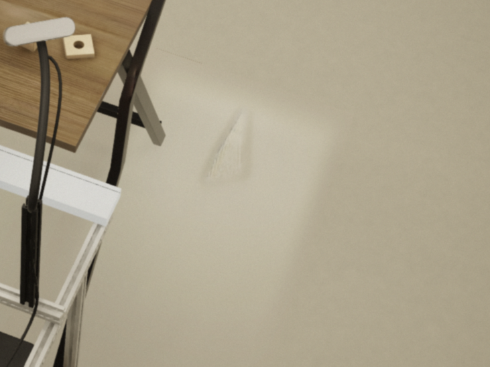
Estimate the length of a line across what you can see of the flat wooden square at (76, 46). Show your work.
Physical span ≈ 4.7 cm
Opposite edges: (64, 48), (93, 45)
Apparent span = √((93 − 64)² + (48 − 45)²) = 29 px
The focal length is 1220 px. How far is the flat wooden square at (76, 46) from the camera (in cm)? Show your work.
Depth = focal length × physical span ÷ apparent span = 1220 × 4.7 ÷ 29 = 197.7 cm
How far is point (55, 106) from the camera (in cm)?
189.4
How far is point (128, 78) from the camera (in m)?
2.06
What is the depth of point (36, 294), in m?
1.63
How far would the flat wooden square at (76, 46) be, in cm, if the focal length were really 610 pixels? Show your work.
Depth = focal length × physical span ÷ apparent span = 610 × 4.7 ÷ 29 = 98.9 cm
